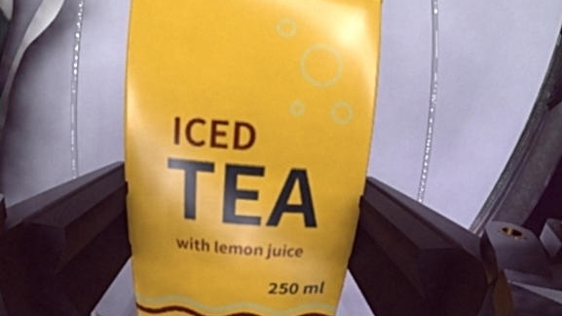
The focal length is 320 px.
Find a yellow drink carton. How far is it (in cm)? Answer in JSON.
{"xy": [247, 71], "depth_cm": 7.2}
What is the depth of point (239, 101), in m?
0.074
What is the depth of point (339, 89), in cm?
7.3
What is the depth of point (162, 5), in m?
0.069
